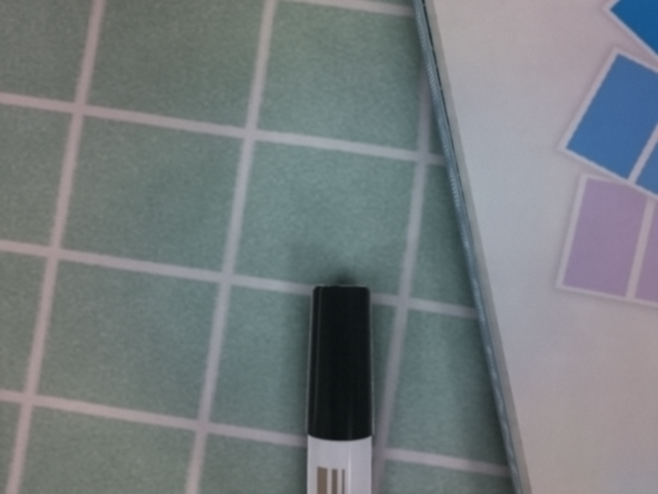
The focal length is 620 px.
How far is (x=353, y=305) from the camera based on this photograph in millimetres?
149

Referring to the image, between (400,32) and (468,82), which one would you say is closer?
(468,82)

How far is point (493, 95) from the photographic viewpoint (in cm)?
14.5

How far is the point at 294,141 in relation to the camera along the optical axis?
0.546 ft

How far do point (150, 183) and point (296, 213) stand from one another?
0.131 ft

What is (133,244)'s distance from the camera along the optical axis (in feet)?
0.543

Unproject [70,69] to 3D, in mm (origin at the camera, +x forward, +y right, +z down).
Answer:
(168, -70, -48)

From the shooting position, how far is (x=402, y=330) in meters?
0.164

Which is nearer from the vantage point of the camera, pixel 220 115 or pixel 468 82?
pixel 468 82

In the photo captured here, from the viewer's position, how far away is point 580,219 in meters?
0.144

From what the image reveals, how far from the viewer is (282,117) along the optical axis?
167mm

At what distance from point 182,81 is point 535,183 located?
95 millimetres

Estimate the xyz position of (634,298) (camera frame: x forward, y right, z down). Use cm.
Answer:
(14.2, 7.0, 1.2)

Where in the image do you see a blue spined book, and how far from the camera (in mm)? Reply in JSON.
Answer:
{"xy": [439, 114], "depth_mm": 160}

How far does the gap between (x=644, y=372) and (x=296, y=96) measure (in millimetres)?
109

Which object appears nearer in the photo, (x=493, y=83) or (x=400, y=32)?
(x=493, y=83)

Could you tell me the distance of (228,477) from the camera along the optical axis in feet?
0.532

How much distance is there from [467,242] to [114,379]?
99mm
